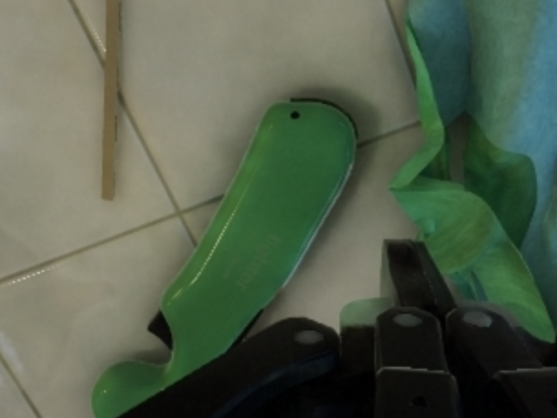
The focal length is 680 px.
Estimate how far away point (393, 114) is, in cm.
27.7
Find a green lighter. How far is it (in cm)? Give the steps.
Location: (300, 139)
Edge pixels: (195, 249), (271, 297)
Span in the image = sqrt((271 - 195)^2 + (297 - 249)^2) = 90 px
True span: about 3.7 cm
Distance from the camera = focal length * true span / span in the image = 680 * 3.7 / 90 = 28.0 cm
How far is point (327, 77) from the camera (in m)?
0.273
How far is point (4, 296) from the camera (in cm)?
31.2
